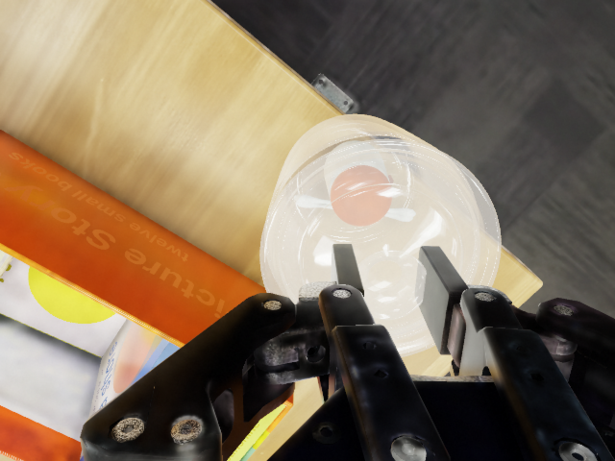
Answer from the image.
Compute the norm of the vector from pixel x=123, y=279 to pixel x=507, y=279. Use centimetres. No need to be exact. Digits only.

24

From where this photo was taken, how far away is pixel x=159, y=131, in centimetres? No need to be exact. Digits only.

27

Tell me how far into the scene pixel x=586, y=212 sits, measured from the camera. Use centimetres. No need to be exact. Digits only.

107

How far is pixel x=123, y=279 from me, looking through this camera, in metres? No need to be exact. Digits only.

0.22

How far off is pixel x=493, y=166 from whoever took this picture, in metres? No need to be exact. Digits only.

1.03

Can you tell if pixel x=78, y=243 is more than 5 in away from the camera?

yes

